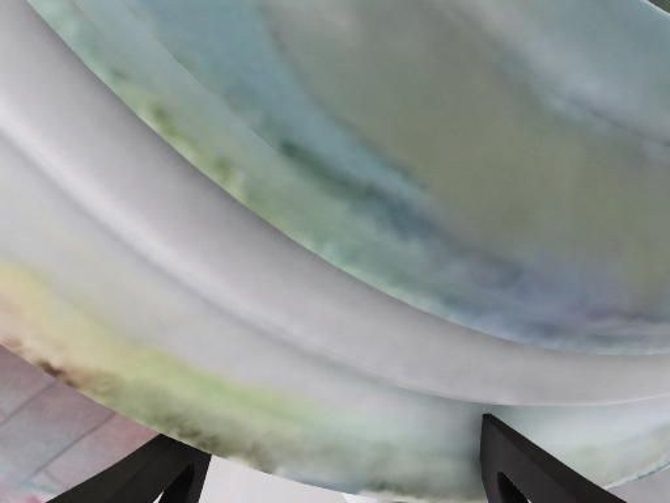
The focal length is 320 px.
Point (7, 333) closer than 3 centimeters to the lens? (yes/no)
no
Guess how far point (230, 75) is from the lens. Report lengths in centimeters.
approx. 4.7 centimeters
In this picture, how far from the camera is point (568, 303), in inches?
approx. 2.6 inches
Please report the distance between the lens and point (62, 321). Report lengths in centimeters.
approx. 6.8 centimeters
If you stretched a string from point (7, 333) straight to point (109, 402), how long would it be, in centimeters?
approx. 2.4 centimeters
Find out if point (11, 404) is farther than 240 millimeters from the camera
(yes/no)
yes
